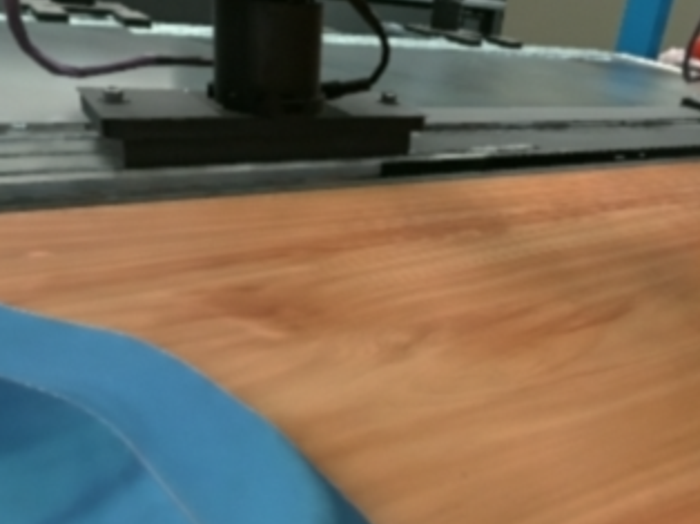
> Distance of the small blue box at pixel (x=652, y=27) from the lens? Roughly is fine.
about 127 cm
> Depth to the point at (x=172, y=76), please. Roughly is fine.
about 58 cm
> How far does the point at (x=172, y=76) sit from the small blue box at pixel (x=652, y=27)? Roughly is fine.
about 107 cm
> is the camera less than 50 cm away from the point at (x=50, y=268)
Return a boolean.
true
> Estimate how far from the lens the point at (x=313, y=317) is. Roughly is fine.
about 23 cm
